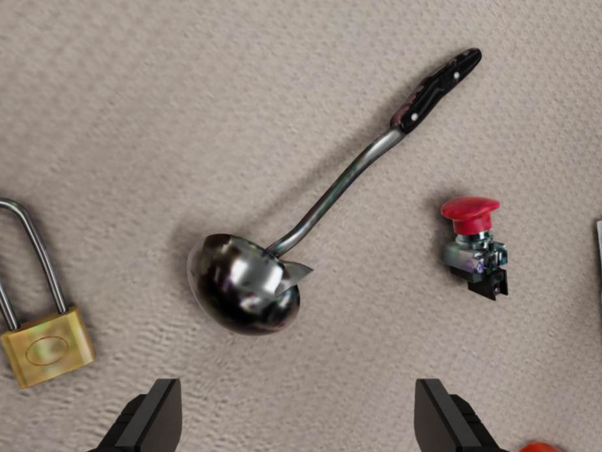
<question>distance camera the red push button switch located at x=484, y=263</question>
<answer>0.307 meters.</answer>
<question>distance camera the orange lanyard located at x=535, y=449</question>
<answer>0.381 meters.</answer>
<question>distance camera the brass padlock located at x=54, y=337</question>
<answer>0.231 meters.</answer>
<question>distance camera the silver ladle located at x=258, y=278</question>
<answer>0.235 meters.</answer>
<question>distance camera point x=383, y=43</question>
<answer>0.294 meters.</answer>
